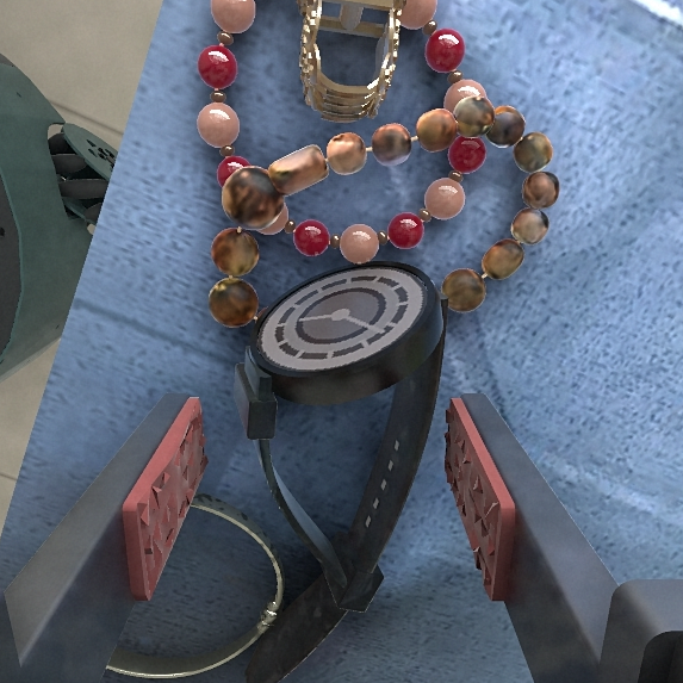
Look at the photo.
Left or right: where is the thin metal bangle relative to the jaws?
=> Left
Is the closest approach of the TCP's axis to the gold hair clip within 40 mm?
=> Nope
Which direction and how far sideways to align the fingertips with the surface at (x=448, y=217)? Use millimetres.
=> Right by 25 mm
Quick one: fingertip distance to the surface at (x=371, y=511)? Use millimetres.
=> 29 mm
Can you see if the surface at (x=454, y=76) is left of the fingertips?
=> Nope
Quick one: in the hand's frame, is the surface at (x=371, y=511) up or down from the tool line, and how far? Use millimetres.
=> Down by 25 mm
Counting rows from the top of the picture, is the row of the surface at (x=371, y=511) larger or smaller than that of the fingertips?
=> Larger
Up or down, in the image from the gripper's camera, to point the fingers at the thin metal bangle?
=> Down
